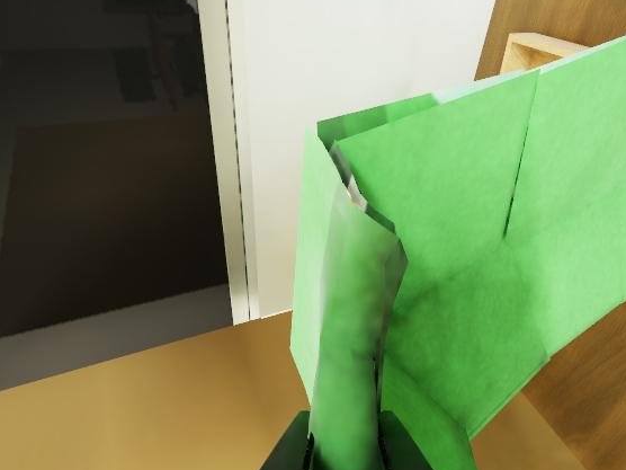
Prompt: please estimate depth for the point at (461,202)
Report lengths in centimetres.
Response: Approximately 15 centimetres

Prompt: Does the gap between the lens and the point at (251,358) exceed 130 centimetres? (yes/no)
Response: No

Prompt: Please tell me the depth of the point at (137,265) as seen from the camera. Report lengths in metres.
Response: Approximately 0.70 metres

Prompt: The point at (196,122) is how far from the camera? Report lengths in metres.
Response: Approximately 0.60 metres

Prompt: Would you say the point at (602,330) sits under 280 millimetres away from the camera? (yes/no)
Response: No

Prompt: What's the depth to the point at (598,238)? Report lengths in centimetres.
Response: Approximately 21 centimetres

